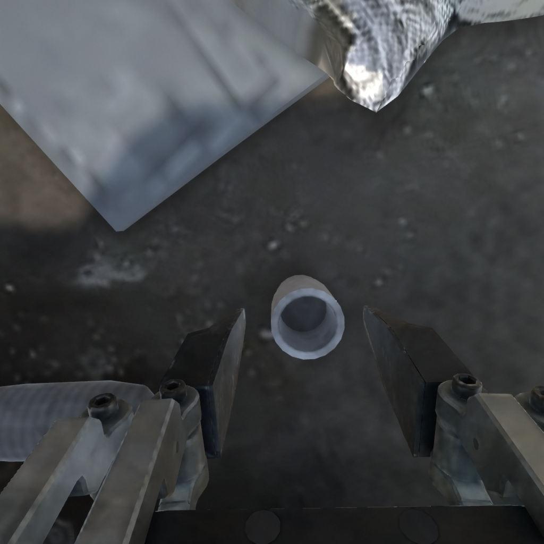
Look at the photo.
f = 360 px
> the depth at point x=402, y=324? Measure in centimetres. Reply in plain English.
That's 10.6 cm.
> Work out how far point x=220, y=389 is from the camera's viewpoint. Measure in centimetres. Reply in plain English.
8.8 cm or so.
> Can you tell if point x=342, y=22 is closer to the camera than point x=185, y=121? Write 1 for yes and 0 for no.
1
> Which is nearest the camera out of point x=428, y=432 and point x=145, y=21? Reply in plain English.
I'd say point x=428, y=432.
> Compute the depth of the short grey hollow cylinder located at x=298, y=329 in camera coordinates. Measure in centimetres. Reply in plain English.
Roughly 15.4 cm.
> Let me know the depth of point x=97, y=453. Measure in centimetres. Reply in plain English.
Close to 6.0 cm.
